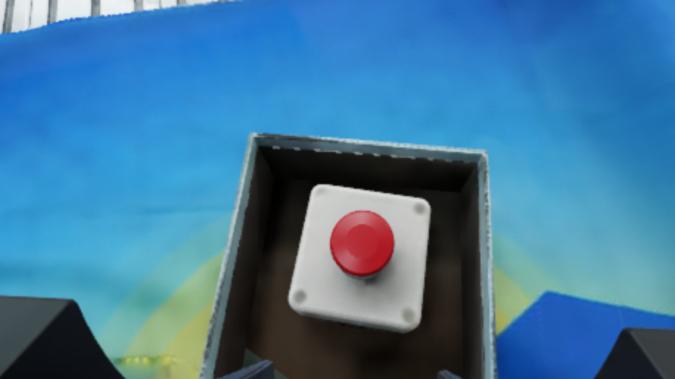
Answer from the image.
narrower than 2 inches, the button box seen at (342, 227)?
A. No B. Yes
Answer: A
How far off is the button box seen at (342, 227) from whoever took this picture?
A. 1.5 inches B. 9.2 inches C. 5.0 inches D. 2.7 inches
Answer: B
